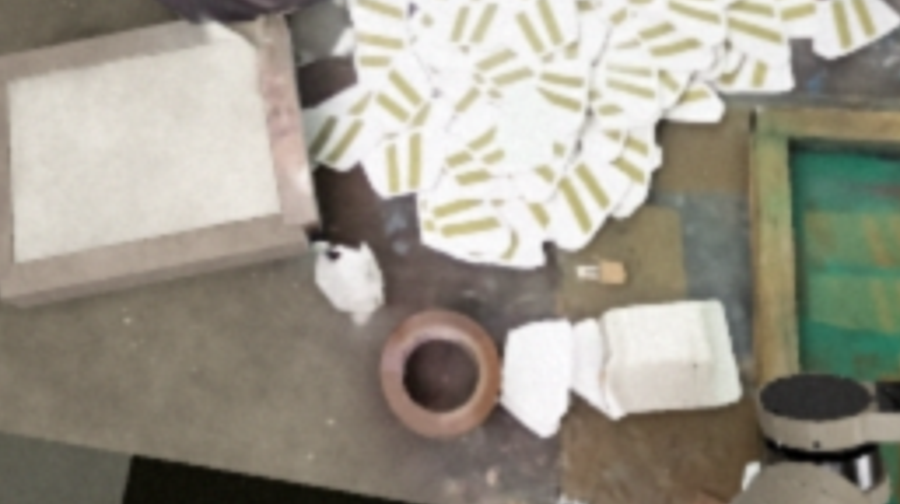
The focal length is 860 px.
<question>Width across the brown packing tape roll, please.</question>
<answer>About 11.8 cm.</answer>
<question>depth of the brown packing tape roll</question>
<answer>About 84.2 cm.</answer>
